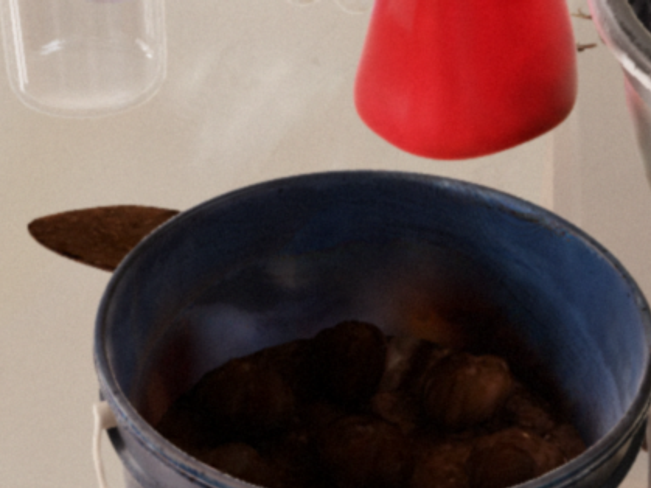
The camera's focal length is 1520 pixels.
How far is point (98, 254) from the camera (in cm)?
72.5
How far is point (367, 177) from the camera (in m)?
0.51
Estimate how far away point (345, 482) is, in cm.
47.1
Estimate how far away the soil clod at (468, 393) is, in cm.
50.1
